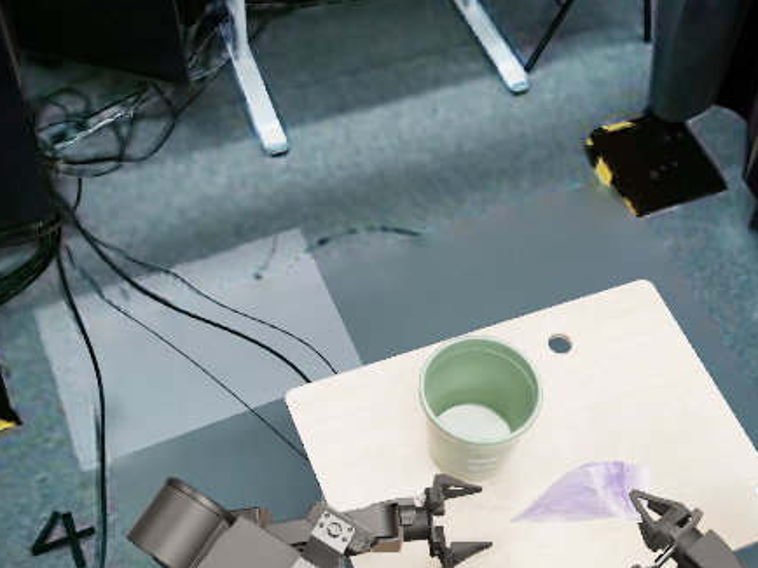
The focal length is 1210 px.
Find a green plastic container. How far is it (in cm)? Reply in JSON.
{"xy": [465, 418], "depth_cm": 228.4}
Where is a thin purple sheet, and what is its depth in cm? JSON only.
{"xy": [592, 490], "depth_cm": 198.3}
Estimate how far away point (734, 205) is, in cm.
351.7
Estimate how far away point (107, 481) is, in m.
2.83
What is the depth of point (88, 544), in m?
2.74
